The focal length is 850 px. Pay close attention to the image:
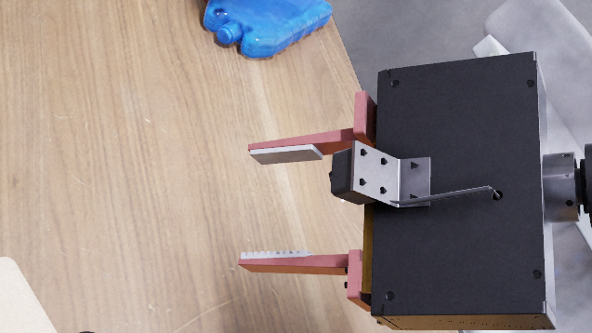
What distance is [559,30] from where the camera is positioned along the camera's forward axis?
3.481 feet

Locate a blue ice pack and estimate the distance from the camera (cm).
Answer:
(264,17), 85.2 cm

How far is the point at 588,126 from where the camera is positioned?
975 mm

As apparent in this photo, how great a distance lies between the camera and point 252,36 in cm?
82.2

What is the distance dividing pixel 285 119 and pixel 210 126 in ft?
0.253

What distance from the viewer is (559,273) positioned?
94.6 centimetres

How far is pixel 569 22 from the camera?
1069 millimetres

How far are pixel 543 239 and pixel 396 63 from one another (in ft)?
4.816

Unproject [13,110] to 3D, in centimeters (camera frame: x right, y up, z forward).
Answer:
(-23.0, 4.6, 68.9)

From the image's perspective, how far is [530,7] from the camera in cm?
110.7

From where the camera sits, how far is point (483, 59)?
45.6 centimetres

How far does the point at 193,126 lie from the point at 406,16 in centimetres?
110.8

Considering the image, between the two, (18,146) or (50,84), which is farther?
(50,84)

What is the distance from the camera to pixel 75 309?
0.572 m

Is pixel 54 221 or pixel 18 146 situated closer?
pixel 54 221

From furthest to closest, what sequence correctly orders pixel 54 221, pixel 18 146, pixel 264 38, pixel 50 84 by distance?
pixel 264 38
pixel 50 84
pixel 18 146
pixel 54 221

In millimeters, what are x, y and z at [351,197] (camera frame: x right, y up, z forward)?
(29, -16, 437)

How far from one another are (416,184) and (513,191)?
0.050 meters
